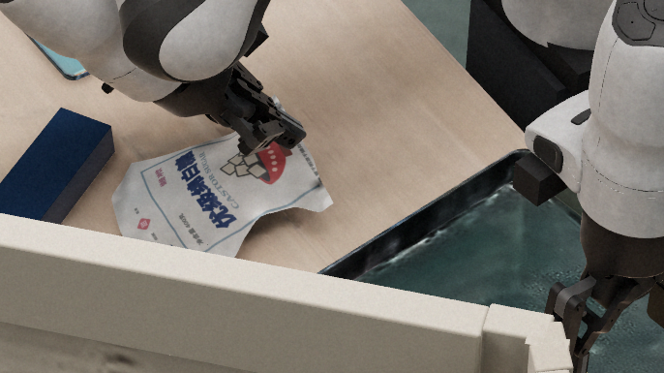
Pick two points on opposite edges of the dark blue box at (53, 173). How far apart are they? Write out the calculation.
Real size ≈ 6.1 cm
Endpoints: (25, 151), (81, 196)
Size in pixels = √((81 - 25)² + (196 - 151)²) = 72 px
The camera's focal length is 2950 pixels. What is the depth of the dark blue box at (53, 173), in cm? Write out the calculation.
Depth = focal length × real size / size in pixels = 2950 × 6.1 / 72 = 249.9 cm
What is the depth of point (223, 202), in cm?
245.6
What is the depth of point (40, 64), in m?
2.621
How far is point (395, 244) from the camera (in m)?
2.447
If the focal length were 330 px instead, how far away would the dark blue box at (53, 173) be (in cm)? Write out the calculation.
Depth = focal length × real size / size in pixels = 330 × 6.1 / 72 = 28.0 cm
